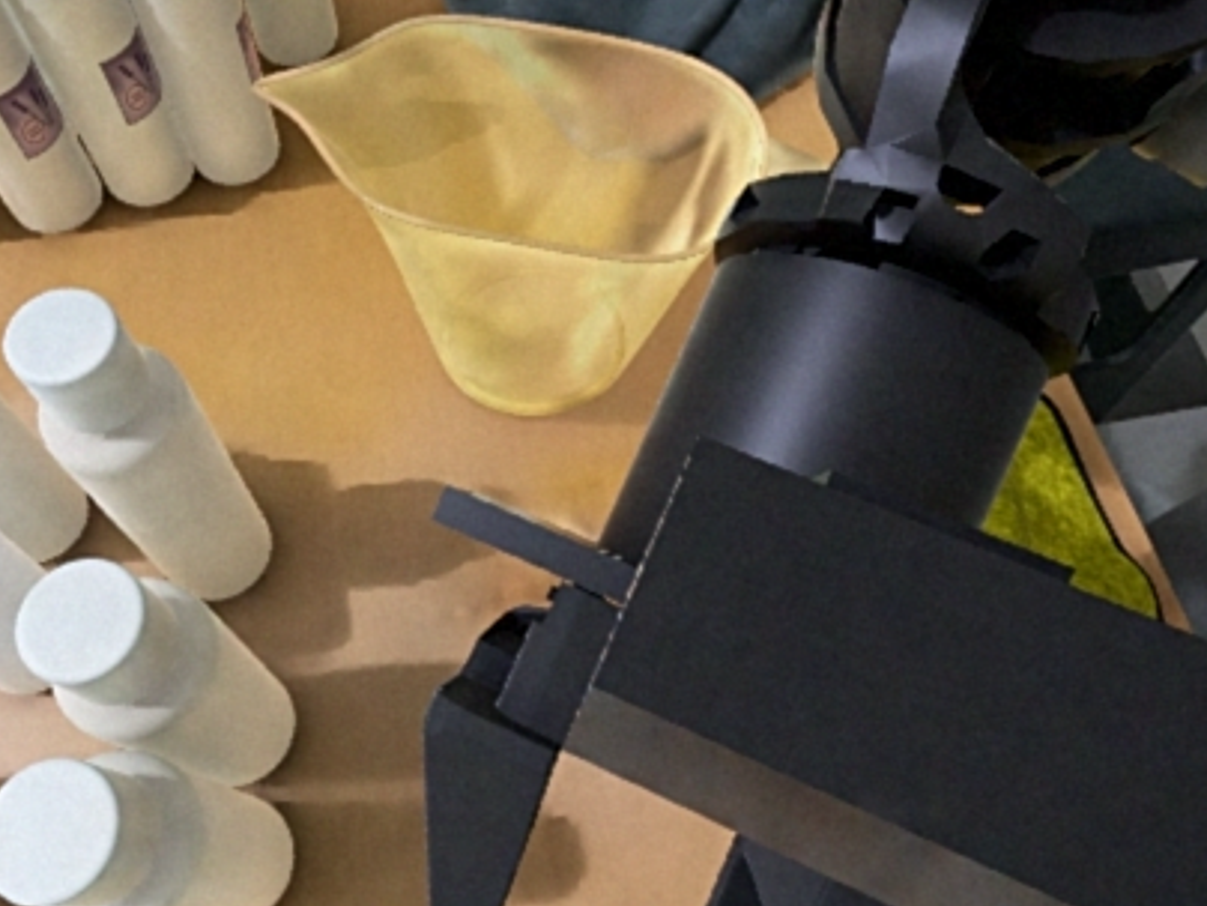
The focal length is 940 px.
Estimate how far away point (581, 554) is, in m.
0.137
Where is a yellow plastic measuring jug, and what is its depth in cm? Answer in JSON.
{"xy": [536, 222], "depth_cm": 36.0}
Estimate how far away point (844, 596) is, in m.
0.068
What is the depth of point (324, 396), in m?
0.357
